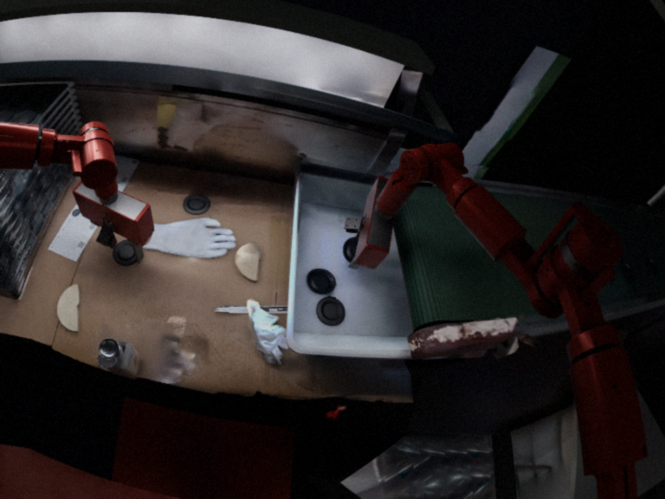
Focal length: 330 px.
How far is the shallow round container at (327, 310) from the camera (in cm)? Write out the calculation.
Physical size ≈ 6.6 cm
Opposite edges: (320, 300), (341, 322)
Apparent size = √((341 − 320)² + (322 − 300)²) = 30 px
Depth = focal length × physical size / apparent size = 330 × 6.6 / 30 = 72.6 cm
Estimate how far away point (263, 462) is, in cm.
87.2
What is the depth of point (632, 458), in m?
0.153
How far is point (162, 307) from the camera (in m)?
0.591
